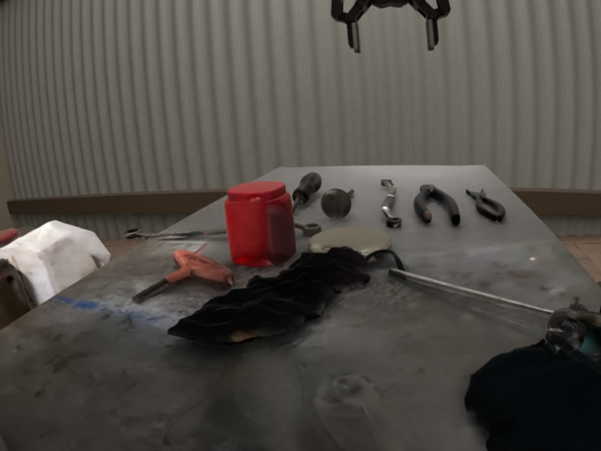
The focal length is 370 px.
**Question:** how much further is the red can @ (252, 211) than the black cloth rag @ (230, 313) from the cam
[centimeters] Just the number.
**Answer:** 9.2

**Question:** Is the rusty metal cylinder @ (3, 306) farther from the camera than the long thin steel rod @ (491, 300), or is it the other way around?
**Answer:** rusty metal cylinder

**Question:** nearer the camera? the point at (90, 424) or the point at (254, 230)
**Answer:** point at (90, 424)

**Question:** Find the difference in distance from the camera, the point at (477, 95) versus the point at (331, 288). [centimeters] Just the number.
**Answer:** 73.3

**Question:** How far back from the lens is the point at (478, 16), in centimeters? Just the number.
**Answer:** 91.3

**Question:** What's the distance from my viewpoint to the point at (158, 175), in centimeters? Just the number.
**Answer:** 139.8

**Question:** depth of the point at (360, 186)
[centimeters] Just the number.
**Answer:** 63.5

